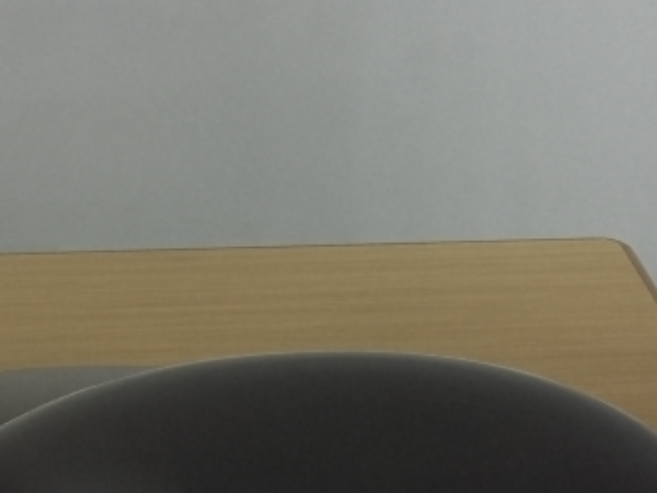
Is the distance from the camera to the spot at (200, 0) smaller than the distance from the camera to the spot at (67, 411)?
Nope.
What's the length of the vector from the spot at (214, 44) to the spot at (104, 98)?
2.3 centimetres.
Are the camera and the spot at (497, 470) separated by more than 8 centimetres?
Yep.
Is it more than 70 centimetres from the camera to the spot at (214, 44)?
Nope.
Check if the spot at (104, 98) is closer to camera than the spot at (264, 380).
Nope.
